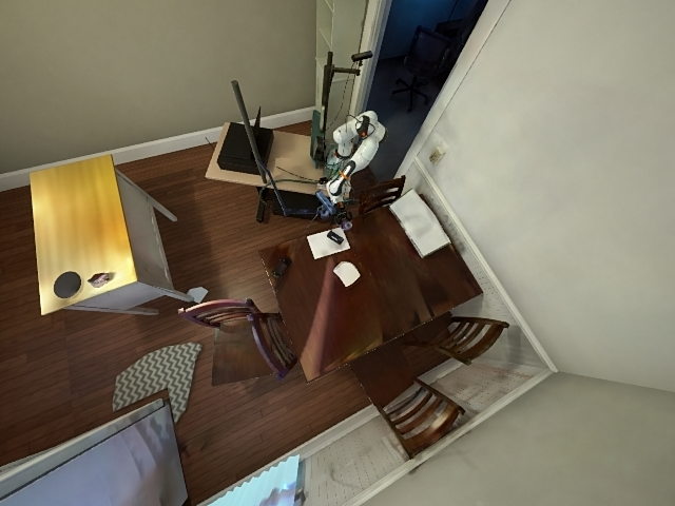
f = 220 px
Depth reading at the zigzag floor mat near (176, 358) in m? It's about 2.00 meters away.
What's the distance between the wooden chair near (367, 195) and the zigzag floor mat near (176, 358) in m? Somewhere around 2.26 meters.
the depth at the surface at (554, 452) in m? The depth is 0.95 meters.
is the surface at (518, 431) nearer to camera compared to the wooden chair near (367, 195)
Reply YES or NO. YES.
